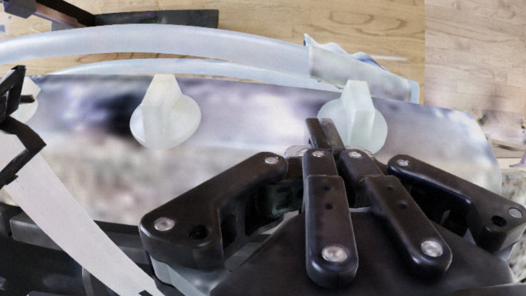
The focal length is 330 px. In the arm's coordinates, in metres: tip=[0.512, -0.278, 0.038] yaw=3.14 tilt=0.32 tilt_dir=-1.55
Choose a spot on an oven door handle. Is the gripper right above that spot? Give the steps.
Oven door handle: pixel (203, 44)
Going straight down, the gripper lands at: (306, 126)
Offset right in the picture ≈ -0.081 m
Offset up in the picture ≈ 0.062 m
Picture right, in the arm's axes = (cos(yaw), sin(yaw)) = (cos(3.14), sin(3.14)) = (-1.000, 0.002)
Picture up, in the arm's axes = (-sin(yaw), cos(yaw)) = (-0.002, -1.000)
Move = offset right × picture right + offset up × picture up = -0.081 × (-1.000, 0.002) + 0.062 × (-0.002, -1.000) = (0.081, -0.062) m
Goal = tip + move = (0.512, -0.278) + (0.081, -0.062) = (0.593, -0.340) m
Length of the move = √(0.081² + (-0.062)²) = 0.102 m
Lined up (within 0.02 m)? 0.102 ≥ 0.02, so no
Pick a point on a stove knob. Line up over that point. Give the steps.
Stove knob: pixel (157, 111)
Going straight down, the gripper lands at: (306, 126)
Offset right in the picture ≈ -0.089 m
Offset up in the picture ≈ 0.009 m
Picture right, in the arm's axes = (cos(yaw), sin(yaw)) = (cos(3.14), sin(3.14)) = (-1.000, 0.002)
Picture up, in the arm's axes = (-sin(yaw), cos(yaw)) = (-0.002, -1.000)
Move = offset right × picture right + offset up × picture up = -0.089 × (-1.000, 0.002) + 0.009 × (-0.002, -1.000) = (0.089, -0.009) m
Goal = tip + move = (0.512, -0.278) + (0.089, -0.009) = (0.601, -0.287) m
Length of the move = √(0.089² + (-0.009)²) = 0.089 m
Lined up before moving (within 0.02 m)? 0.089 ≥ 0.02, so no
